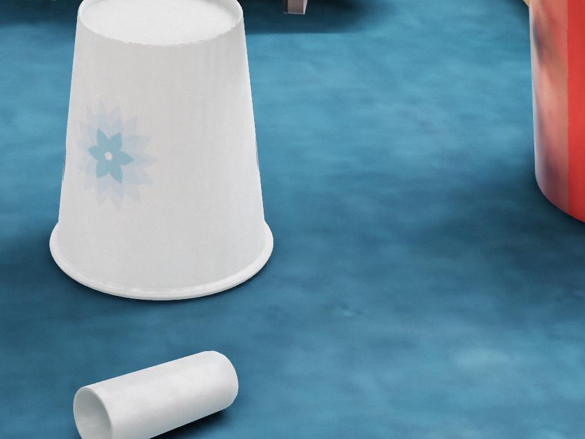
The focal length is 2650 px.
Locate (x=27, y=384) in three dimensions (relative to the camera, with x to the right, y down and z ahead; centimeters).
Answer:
(-8.1, 5.1, 81.7)

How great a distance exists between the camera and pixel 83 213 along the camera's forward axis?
2.834ft

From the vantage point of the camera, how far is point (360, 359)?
2.736ft

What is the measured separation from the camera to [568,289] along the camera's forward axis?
2.872ft

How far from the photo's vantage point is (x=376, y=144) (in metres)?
0.966

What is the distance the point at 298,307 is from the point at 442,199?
0.092m

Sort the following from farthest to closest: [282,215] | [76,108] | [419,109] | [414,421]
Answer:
[419,109] > [282,215] > [76,108] > [414,421]

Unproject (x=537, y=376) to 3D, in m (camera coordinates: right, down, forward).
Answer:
(0.076, 0.049, 0.827)

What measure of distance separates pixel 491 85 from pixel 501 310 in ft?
0.559

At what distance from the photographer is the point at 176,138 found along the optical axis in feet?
2.767

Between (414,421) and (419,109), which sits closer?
(414,421)

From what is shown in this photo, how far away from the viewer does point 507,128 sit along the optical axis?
98.0 centimetres

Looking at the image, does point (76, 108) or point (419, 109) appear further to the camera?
point (419, 109)

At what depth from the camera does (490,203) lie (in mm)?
928

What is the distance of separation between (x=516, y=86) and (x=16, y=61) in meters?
0.192

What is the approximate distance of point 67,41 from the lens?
1039 millimetres

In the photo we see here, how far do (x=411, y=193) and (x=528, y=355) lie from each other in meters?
0.113

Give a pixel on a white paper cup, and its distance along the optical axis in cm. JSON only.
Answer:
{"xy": [161, 179], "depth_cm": 84.8}
